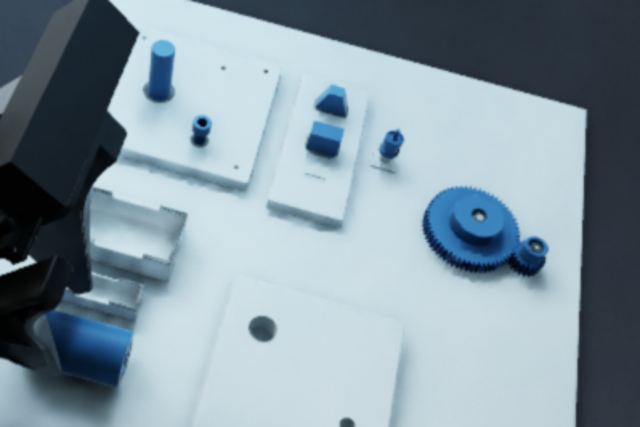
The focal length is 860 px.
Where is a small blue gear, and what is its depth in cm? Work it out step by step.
Position in the image: (528, 267)
Edges: (521, 274), (537, 236)
Size in the image = √((537 - 521)² + (274 - 236)²) = 41 px
True size ≈ 2.6 cm
Depth = focal length · true size / size in the image = 860 · 2.6 / 41 = 54.5 cm
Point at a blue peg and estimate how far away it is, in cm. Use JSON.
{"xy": [159, 65], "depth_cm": 56.0}
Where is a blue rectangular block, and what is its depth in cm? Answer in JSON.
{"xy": [324, 134], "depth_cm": 56.7}
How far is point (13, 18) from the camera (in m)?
0.632
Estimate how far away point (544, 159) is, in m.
0.612
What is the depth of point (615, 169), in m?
0.623
